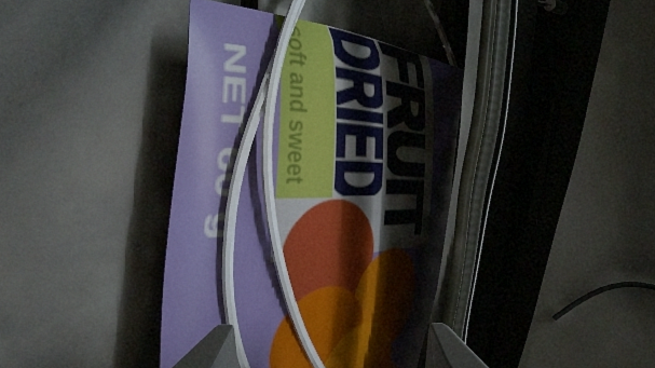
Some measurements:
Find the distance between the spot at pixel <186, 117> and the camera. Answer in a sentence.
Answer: The spot at pixel <186, 117> is at a depth of 14.4 cm.
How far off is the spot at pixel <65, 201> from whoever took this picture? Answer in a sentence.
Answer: The spot at pixel <65, 201> is at a depth of 14.9 cm.
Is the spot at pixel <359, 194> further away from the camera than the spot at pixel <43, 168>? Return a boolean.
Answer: true
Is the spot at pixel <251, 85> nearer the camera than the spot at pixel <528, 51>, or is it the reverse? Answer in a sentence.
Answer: In the depth comparison of the spot at pixel <251, 85> and the spot at pixel <528, 51>, the closer one is the spot at pixel <251, 85>.
